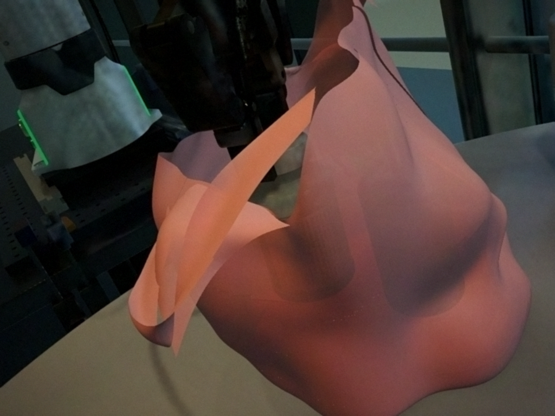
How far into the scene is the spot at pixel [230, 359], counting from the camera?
34.9 centimetres
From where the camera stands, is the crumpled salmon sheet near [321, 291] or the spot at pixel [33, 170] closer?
The crumpled salmon sheet near [321, 291]
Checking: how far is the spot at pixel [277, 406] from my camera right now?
30.4 centimetres
